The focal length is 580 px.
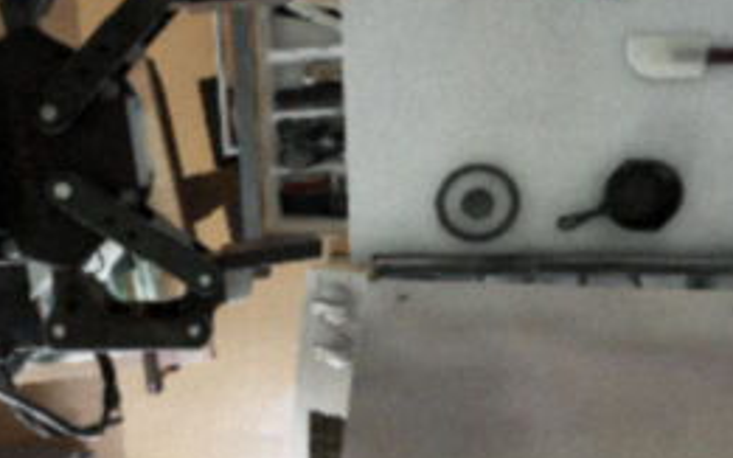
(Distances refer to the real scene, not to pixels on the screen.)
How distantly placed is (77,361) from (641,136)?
1.041 meters

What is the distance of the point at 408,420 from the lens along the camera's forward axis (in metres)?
0.193

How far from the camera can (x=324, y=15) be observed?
922mm

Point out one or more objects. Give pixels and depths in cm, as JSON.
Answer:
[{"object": "counter drawer", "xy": [254, 200], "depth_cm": 90.6}, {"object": "small black pan", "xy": [661, 195], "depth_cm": 84.7}]

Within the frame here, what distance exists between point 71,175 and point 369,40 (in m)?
0.689

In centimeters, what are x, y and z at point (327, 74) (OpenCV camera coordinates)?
(-7.9, -25.3, 95.1)

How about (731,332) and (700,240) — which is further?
(700,240)

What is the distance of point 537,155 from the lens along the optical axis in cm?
84.3

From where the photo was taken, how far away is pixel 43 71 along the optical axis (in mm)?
175

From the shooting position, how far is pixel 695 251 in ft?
2.833

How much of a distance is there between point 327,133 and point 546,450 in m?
0.824

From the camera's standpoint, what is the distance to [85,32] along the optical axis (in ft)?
5.505

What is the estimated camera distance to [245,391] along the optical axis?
1885 mm

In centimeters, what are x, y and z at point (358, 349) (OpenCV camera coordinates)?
(-0.8, 5.1, 24.9)

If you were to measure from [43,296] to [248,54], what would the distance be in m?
0.613

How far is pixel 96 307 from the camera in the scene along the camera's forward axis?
19.2 cm
